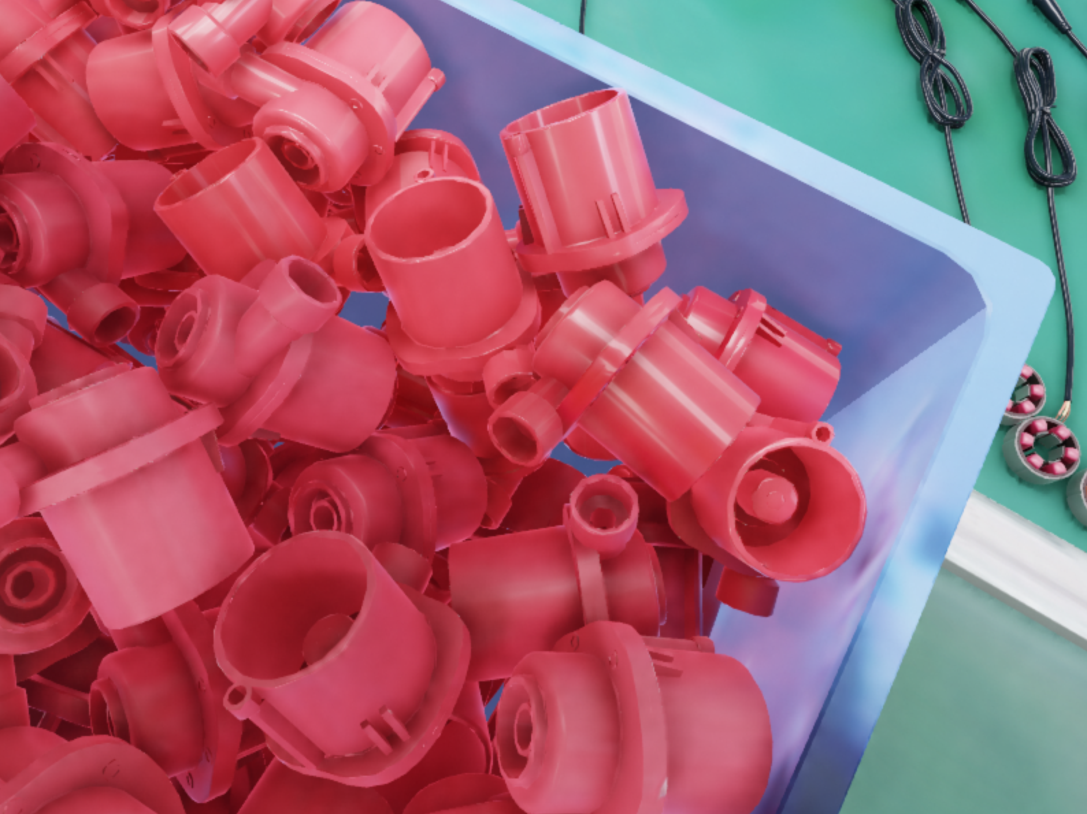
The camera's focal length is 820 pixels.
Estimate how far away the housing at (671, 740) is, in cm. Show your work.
Physical span ≈ 7.3 cm
Edges: (501, 773), (770, 722)
Apparent span = √((770 - 501)² + (773 - 722)²) = 274 px
Distance from the camera = focal length · physical span / apparent span = 820 · 7.3 / 274 = 21.8 cm
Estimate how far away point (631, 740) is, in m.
0.200
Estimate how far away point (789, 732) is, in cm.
22.9
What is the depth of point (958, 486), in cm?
24.0
